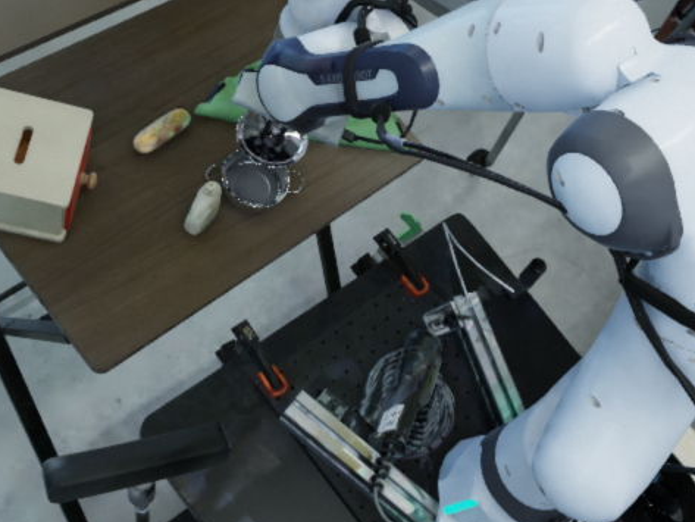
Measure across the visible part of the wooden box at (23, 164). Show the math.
Actual size ≈ 18.3 cm
Endpoints: (8, 232), (40, 97)
Size in the image = √((40 - 8)² + (232 - 97)²) = 139 px
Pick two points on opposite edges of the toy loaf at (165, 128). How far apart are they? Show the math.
Actual size ≈ 9.7 cm
Endpoints: (135, 148), (188, 113)
Size in the image = √((188 - 135)² + (148 - 113)²) = 64 px
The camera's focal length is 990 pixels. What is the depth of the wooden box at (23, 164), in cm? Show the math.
Depth = focal length · actual size / size in the image = 990 · 18.3 / 139 = 130.3 cm
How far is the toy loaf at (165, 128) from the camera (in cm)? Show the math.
Depth = focal length · actual size / size in the image = 990 · 9.7 / 64 = 150.0 cm
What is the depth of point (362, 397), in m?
1.327
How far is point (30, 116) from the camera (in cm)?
128.1
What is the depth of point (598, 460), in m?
0.892
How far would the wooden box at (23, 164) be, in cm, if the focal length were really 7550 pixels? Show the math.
Depth = focal length · actual size / size in the image = 7550 · 18.3 / 139 = 994.0 cm
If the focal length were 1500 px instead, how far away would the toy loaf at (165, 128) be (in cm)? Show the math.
Depth = focal length · actual size / size in the image = 1500 · 9.7 / 64 = 227.3 cm
